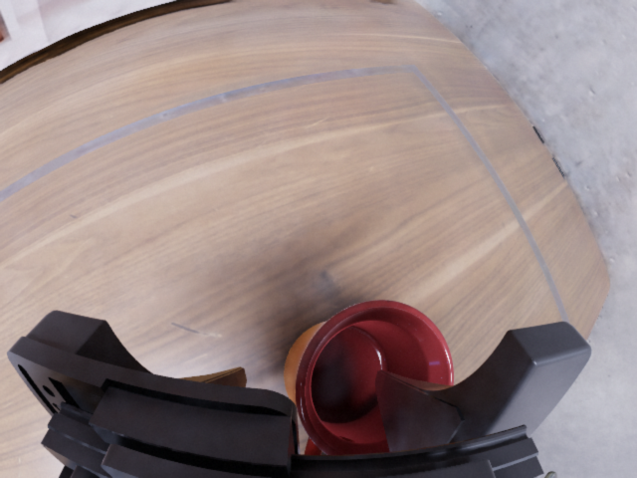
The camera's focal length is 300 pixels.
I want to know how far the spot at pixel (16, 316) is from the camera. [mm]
~151 mm
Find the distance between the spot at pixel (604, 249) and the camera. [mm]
~362 mm
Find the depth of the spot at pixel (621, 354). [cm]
~34.3 cm
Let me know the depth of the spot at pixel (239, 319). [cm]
~20.6 cm
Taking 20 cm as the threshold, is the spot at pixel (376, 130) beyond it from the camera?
yes
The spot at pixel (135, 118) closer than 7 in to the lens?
no
